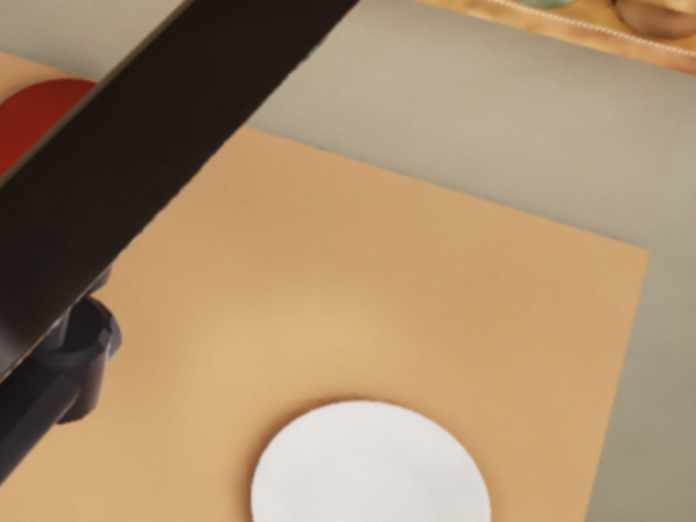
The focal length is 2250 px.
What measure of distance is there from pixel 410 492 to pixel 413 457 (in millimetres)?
15

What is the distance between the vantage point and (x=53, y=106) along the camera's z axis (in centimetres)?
96.8

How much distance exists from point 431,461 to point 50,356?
299 millimetres

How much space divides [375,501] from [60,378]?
0.28 meters

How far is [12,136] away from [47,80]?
36 mm

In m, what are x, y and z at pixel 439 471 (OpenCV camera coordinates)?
(0.036, 0.084, 0.895)

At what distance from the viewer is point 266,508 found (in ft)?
2.85

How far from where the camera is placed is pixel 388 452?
90.0cm

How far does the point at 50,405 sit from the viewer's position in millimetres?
625

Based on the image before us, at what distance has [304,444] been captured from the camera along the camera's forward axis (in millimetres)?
891

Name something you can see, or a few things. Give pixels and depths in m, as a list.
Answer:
- small white dish (346, 514): 0.883 m

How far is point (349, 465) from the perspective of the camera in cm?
89.5

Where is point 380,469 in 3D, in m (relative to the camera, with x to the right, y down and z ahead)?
(0.013, 0.083, 0.896)

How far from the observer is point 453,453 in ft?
2.93

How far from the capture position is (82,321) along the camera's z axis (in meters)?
0.64
